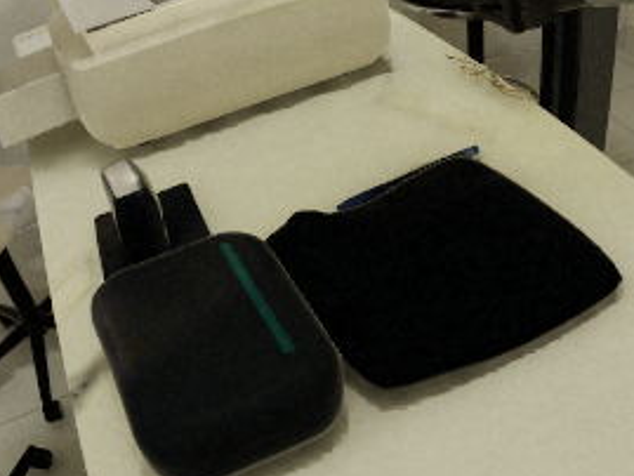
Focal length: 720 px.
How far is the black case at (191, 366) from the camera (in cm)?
42.9
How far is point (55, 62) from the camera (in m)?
0.69
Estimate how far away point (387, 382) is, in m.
0.43
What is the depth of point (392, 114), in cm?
68.7
